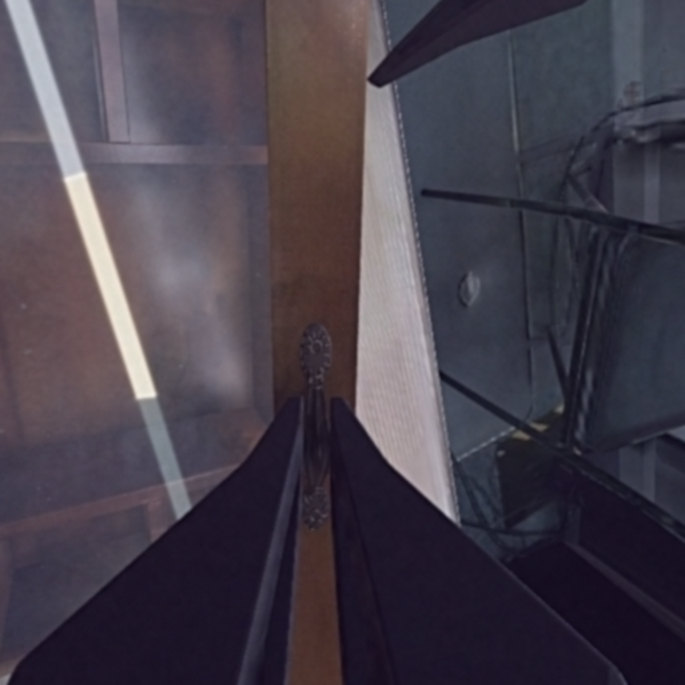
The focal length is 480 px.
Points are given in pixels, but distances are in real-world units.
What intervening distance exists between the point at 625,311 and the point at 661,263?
3.81 inches

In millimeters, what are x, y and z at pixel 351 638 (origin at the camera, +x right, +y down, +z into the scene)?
(1, 51, 89)

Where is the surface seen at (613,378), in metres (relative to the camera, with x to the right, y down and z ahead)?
(0.442, 0.054, 0.838)

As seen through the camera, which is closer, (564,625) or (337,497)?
(564,625)

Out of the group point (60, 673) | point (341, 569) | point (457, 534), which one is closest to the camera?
point (60, 673)

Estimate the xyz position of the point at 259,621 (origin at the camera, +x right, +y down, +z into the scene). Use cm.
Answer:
(-0.9, 2.8, 5.2)

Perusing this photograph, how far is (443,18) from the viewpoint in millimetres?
192

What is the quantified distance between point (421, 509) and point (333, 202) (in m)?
0.068

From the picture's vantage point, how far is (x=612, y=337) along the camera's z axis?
799 millimetres

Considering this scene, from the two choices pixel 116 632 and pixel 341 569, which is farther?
pixel 341 569

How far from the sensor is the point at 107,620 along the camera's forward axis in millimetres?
46

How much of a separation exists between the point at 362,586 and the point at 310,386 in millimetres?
63

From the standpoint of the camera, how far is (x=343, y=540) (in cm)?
9.8

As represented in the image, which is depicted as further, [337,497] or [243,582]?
[337,497]

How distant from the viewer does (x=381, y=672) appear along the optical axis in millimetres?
49

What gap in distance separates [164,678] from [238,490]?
0.030m

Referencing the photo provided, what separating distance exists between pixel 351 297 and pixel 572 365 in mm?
832

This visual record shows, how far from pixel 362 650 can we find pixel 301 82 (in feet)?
0.353

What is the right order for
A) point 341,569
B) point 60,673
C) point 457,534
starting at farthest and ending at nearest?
1. point 341,569
2. point 457,534
3. point 60,673

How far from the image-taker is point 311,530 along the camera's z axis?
0.457 ft

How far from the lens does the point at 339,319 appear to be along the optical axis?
0.117 metres

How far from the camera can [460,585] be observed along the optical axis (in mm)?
53

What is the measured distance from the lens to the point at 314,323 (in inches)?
4.58
